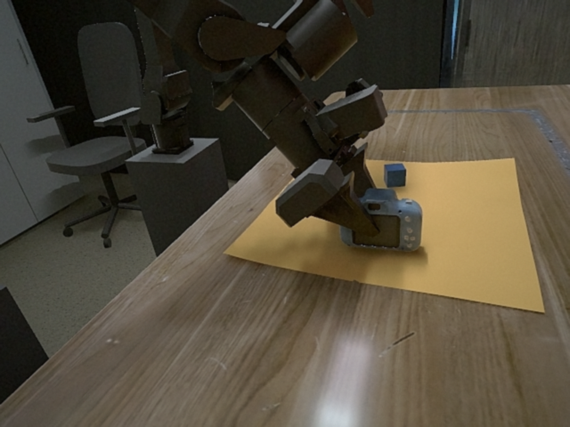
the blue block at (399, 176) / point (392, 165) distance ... 23 millimeters
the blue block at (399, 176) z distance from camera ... 517 millimeters
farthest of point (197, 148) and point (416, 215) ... point (197, 148)
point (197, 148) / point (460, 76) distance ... 1765 millimeters
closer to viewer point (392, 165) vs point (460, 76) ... point (392, 165)
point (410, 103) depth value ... 901 millimeters
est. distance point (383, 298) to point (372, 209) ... 89 millimeters
